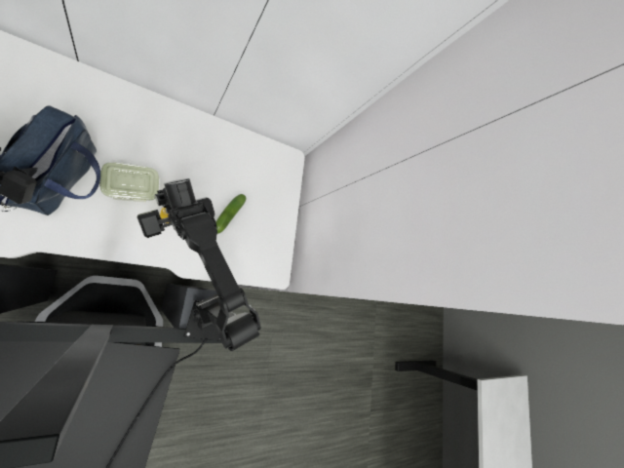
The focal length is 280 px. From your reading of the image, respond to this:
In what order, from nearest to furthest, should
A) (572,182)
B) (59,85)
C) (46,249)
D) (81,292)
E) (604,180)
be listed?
1. (604,180)
2. (572,182)
3. (46,249)
4. (59,85)
5. (81,292)

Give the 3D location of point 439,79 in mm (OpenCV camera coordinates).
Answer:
(314, -381, 694)

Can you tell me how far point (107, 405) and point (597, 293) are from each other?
110.1 centimetres

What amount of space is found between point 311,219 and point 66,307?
3.719ft

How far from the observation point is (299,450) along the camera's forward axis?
182.2cm

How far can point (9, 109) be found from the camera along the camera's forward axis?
747 mm

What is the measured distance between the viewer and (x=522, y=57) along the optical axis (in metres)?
0.532

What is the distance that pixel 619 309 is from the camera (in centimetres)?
36.1

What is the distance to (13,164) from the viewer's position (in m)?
0.613

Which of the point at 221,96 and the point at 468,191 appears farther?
the point at 221,96

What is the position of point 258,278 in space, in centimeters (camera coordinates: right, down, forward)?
(-19.8, 16.5, 104.7)

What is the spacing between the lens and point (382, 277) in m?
0.721

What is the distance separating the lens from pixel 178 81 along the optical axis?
35.15 inches

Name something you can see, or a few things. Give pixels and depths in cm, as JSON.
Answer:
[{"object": "green cucumber", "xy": [241, 198], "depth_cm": 100.9}]

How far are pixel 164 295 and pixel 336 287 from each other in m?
1.101

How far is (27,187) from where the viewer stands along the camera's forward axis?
57.4 centimetres

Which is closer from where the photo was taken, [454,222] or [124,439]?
[454,222]

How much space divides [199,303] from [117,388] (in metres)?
0.323
